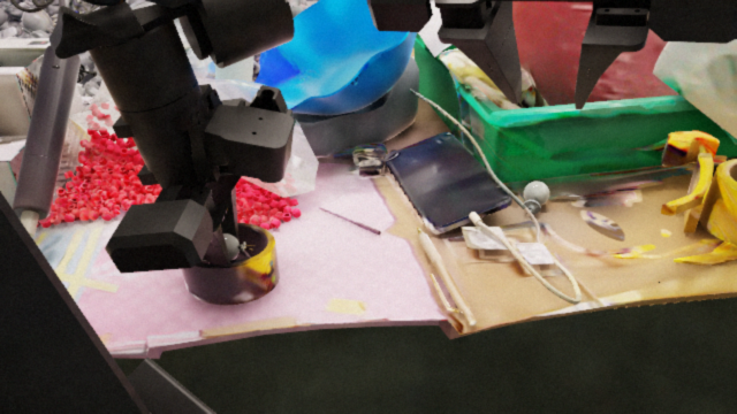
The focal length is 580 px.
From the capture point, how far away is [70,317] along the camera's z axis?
0.131m

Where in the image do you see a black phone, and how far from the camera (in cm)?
(456, 174), 63.2 cm

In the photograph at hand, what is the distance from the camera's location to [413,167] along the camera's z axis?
2.187 ft

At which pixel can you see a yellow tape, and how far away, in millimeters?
(713,190), 570 millimeters

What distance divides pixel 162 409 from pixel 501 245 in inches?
15.62

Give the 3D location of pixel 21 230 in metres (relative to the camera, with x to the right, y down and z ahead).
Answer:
(-0.070, 0.005, 0.117)

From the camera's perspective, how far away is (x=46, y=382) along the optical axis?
0.433 feet

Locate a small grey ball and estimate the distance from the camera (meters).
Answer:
(235,245), 0.487 meters

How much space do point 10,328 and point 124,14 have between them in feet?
0.947

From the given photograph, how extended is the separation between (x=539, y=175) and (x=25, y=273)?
2.019ft

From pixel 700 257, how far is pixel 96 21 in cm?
53.6

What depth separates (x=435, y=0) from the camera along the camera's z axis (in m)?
0.316

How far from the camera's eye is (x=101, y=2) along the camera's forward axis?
1.101ft

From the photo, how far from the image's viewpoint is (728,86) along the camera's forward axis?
23.75 inches

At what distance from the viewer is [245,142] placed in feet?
1.308

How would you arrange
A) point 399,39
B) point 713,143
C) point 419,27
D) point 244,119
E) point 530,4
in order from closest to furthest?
1. point 419,27
2. point 244,119
3. point 713,143
4. point 530,4
5. point 399,39

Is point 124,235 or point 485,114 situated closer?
point 124,235

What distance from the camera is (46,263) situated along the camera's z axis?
0.124 m

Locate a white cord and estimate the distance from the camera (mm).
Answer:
[485,239], 547 mm

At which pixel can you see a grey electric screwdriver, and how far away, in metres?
[37,204], 0.532 metres

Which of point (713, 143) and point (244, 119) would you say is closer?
point (244, 119)

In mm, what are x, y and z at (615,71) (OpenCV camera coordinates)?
(281, -154, 663)
